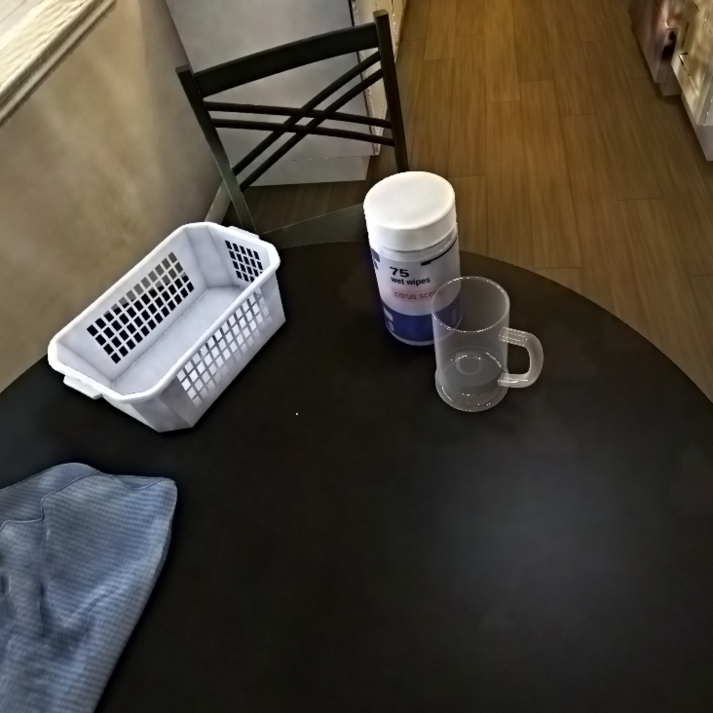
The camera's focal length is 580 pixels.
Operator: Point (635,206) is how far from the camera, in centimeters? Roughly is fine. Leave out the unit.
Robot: 198
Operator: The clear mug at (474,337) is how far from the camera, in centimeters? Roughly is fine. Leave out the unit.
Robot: 61
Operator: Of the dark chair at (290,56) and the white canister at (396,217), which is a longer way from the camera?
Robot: dark chair
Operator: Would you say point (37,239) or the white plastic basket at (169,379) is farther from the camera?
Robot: point (37,239)
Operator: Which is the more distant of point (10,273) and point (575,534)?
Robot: point (10,273)
